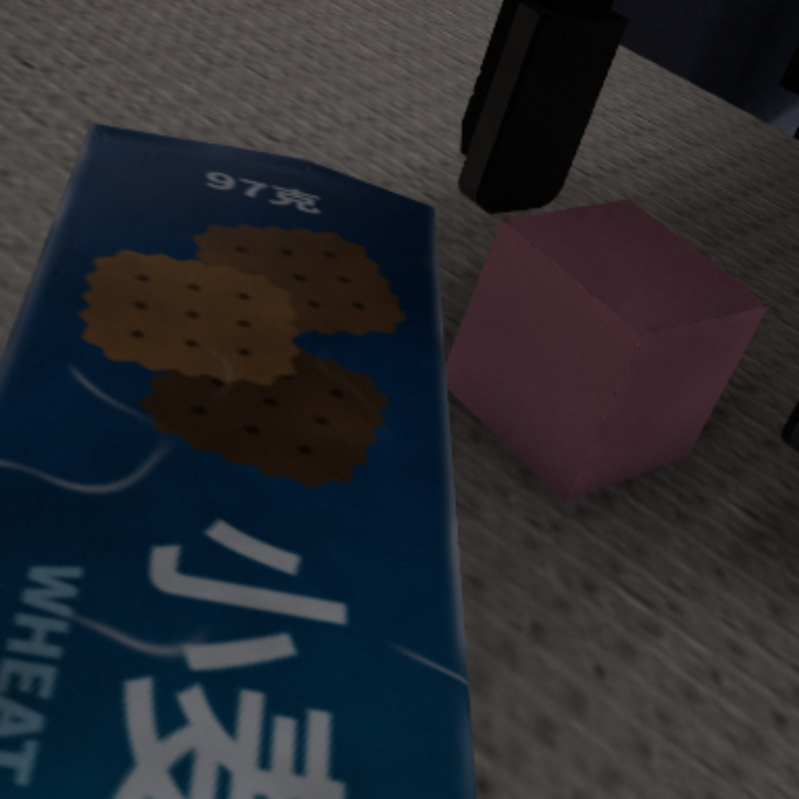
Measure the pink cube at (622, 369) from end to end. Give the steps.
True size ≈ 5.0 cm
Opposite edges: (485, 263), (700, 429)
Size in pixels = sqrt((700 - 485)^2 + (429 - 263)^2) = 272 px
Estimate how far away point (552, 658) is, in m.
0.199
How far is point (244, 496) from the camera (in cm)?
14.1
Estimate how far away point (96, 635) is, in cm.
12.0
